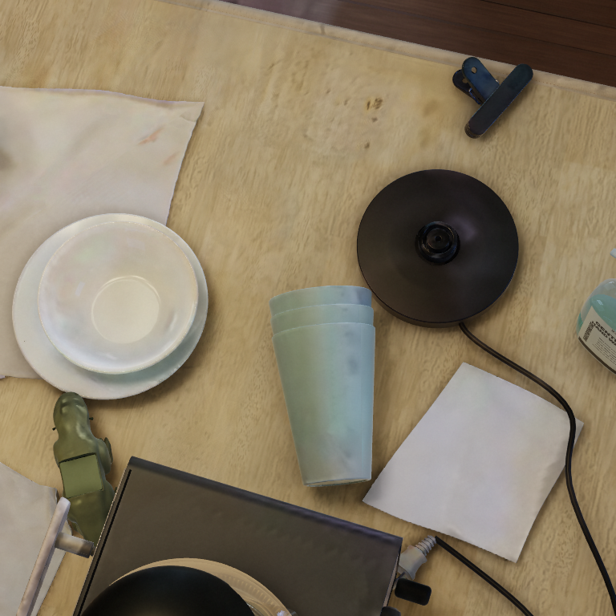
[request] I'm curious how long the stacked cups at (330, 427) is. (in inches)
[reply] Approximately 5.2 inches.
[request] What's the minimum gripper opening that fits around the white bowl at (85, 301), in inches?
[reply] I'd say 5.4 inches.
[request] Tell me the width of the stacked cups at (330, 427) in the real world. (in inches)
[reply] I'd say 2.9 inches.
[request] What is the width of the white napkin at (516, 448), in inches?
[reply] It measures about 5.0 inches.
[request] Please report the distance between the lens and the white bowl at (85, 301). (in inches)
[reply] Somewhere near 48.9 inches.
